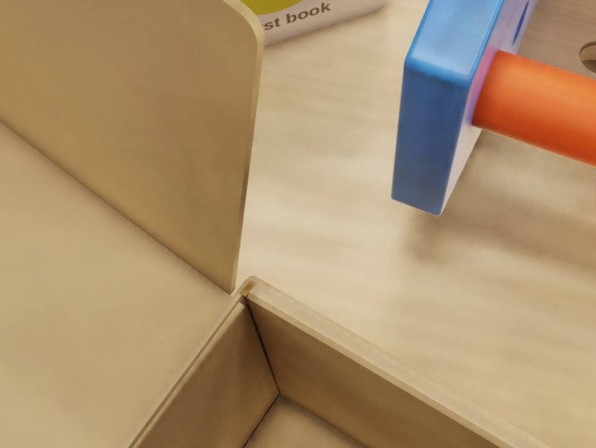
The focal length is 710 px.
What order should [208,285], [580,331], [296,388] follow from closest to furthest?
[208,285] → [296,388] → [580,331]

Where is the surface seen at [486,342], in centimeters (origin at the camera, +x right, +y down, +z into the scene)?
(5.5, 3.5, 20.6)

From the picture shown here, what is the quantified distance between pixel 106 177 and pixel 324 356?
5.5cm

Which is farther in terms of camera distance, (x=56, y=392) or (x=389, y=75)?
(x=389, y=75)

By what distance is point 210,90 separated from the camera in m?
0.099

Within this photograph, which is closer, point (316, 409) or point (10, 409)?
point (10, 409)

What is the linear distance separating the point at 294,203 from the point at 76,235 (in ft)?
0.339

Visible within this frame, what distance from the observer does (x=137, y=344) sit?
13.5 cm

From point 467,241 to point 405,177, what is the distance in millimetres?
52

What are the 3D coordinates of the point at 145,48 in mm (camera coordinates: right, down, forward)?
(-21, -25, 100)

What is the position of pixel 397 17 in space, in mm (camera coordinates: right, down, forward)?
(38, -79, 270)

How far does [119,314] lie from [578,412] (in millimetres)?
131

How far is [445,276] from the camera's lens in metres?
0.217

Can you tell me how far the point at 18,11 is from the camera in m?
0.110

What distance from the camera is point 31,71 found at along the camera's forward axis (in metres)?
0.121

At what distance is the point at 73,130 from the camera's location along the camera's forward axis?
12.7 cm

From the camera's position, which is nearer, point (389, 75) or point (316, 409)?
point (316, 409)

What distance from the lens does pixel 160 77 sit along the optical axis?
4.06 inches

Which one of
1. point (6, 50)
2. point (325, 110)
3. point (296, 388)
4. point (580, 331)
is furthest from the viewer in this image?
point (325, 110)

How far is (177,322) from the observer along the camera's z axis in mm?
138

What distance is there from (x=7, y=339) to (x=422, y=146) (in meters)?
0.097

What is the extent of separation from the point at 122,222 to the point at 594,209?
155mm

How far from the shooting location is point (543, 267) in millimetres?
217
